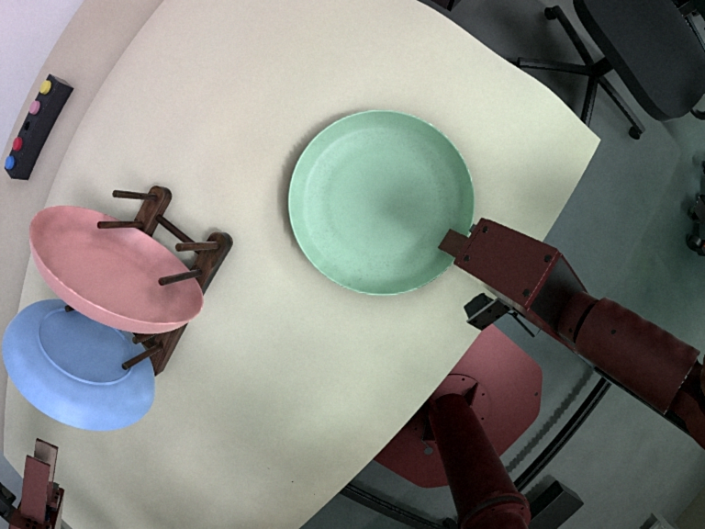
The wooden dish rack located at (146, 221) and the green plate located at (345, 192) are 24.1 cm apart.
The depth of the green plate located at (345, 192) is 37.6 cm.
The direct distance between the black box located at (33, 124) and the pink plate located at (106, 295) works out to 36.4 cm.
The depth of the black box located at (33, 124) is 35.0 cm.
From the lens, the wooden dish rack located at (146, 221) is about 37.3 cm away.
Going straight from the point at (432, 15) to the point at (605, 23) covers 69.3 cm.
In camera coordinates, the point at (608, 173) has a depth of 109.9 cm.
